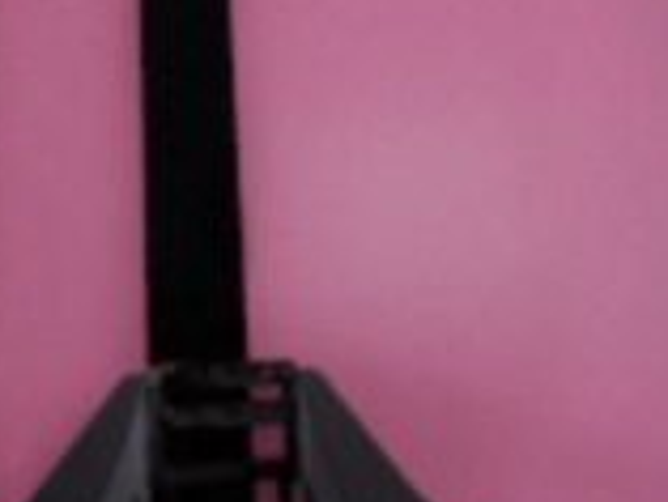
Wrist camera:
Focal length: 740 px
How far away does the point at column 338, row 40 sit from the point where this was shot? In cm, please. ~13.7 centimetres
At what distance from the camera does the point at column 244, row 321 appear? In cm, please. ~12.7 centimetres
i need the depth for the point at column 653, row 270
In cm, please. ~14.1 centimetres
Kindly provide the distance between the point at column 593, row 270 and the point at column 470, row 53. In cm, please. ~4.5 centimetres
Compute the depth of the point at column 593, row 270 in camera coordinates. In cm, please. ~13.9 centimetres
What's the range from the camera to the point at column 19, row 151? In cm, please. ~12.6 centimetres
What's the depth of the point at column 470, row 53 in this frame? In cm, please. ~14.0 centimetres
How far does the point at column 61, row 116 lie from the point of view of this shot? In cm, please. ~12.8 centimetres
